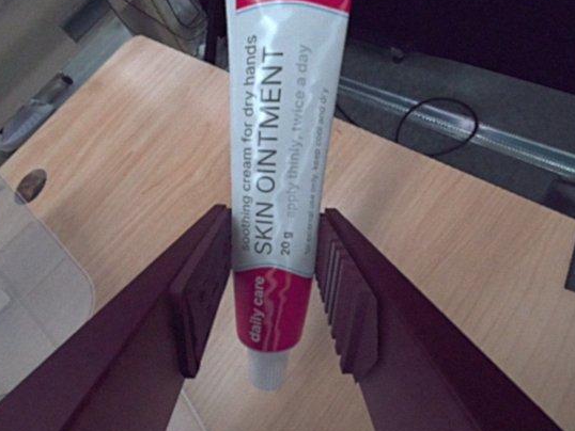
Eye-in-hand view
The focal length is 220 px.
distance from camera to the surface at (81, 202), in m? No need to be exact.
0.23 m.
depth from camera for the surface at (11, 177)
(Unit: m) No need to be exact.
0.27 m.
Which is the more faraway one, the surface at (193, 194) or the surface at (490, 174)?
The surface at (490, 174).
Camera-wise, the surface at (32, 142) or the surface at (197, 254), which is closer?
The surface at (197, 254).
Looking at this photo, what's the depth of the surface at (296, 182), in m? No need to be exact.
0.06 m.
